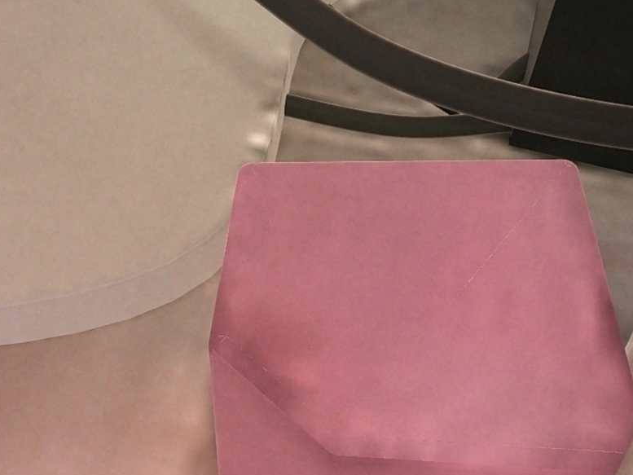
| lens-to-surface at <547, 437> distance (cm) | 15 |
| farther one between the surface at <379, 436> and the surface at <496, 224> | surface at <496, 224> |
| the surface at <236, 403> depth (from camera) (cm) | 17 |
